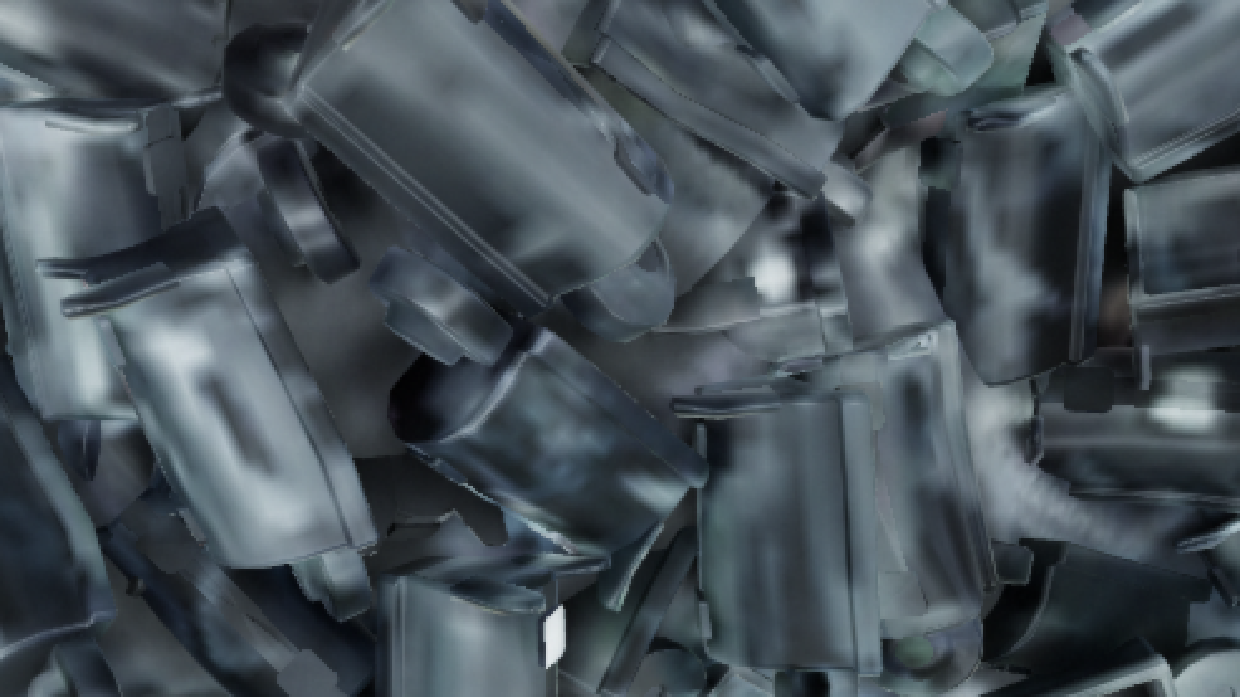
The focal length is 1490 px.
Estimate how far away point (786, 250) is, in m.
0.128
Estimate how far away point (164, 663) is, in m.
0.135
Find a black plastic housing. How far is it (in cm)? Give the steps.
Location: (572, 217)
Endpoints: (425, 231), (571, 65)
Size in the image = √((571 − 425)² + (231 − 65)²) = 221 px
Real size ≈ 1.6 cm
Depth = focal length × real size / size in the image = 1490 × 1.6 / 221 = 10.8 cm
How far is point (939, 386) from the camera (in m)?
0.132
